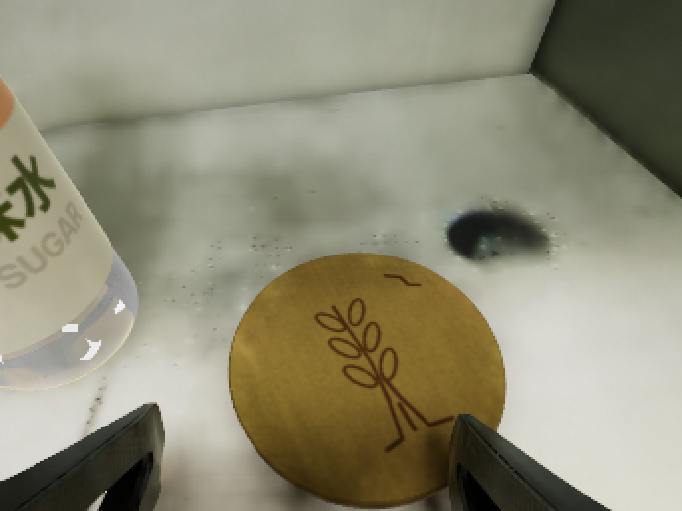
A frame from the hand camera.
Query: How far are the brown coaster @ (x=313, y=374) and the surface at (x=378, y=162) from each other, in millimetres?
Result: 142 mm
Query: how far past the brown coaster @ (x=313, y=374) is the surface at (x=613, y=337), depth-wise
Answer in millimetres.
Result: 25 mm
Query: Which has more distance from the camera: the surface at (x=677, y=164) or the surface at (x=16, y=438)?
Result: the surface at (x=677, y=164)
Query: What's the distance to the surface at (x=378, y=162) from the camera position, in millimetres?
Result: 228 mm
